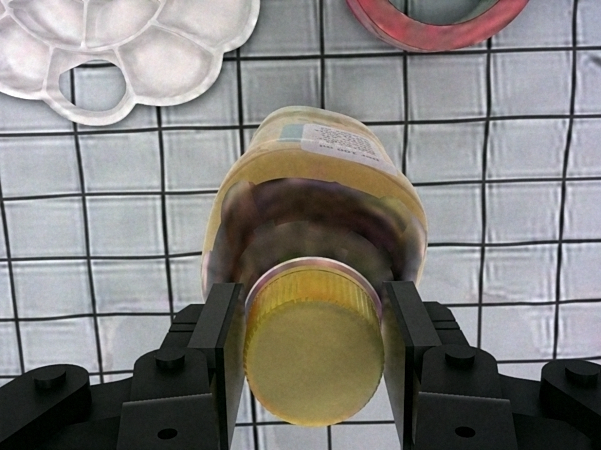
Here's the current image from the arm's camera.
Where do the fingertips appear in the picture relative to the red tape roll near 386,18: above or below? Below.
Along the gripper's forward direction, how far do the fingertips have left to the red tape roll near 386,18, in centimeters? Roughly 22.6 centimeters.
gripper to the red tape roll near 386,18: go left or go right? Right.
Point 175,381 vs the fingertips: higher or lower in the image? Lower.
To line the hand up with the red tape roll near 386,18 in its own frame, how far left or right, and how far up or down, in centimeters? Right 3.9 centimeters and up 7.3 centimeters.
